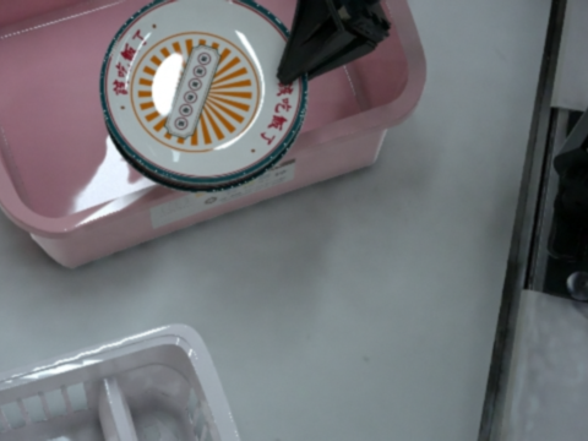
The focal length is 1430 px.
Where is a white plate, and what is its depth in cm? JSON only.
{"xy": [213, 90], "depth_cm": 123.3}
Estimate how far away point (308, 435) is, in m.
1.339
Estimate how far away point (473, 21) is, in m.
1.502
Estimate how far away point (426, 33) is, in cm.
149.6
